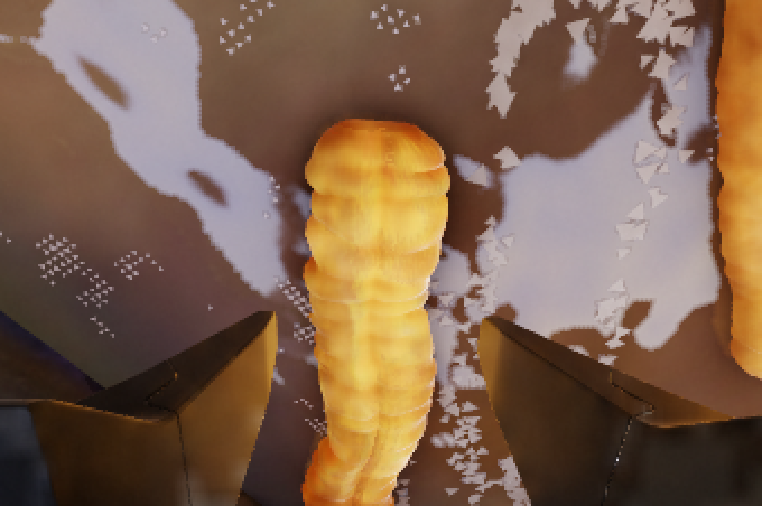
How should the jaws travel relative to themselves to get to the point at (32, 227)? Use millimetres. Write numbers in words. Left: one hundred seven millimetres / up: sixteen millimetres / forward: forty-five millimetres.
What forward distance along the approach axis separates the fingertips from the dough stick @ (357, 325)? Use millimetres. Write numbers in words. Forty-one millimetres.
teleop check: sideways distance from claw to the dough stick @ (357, 325)? Use millimetres. Write numbers in words. Left: five millimetres.
Fingertips: closer than 40 millimetres to the point at (406, 415)? Write 1 for yes and 0 for no. 0
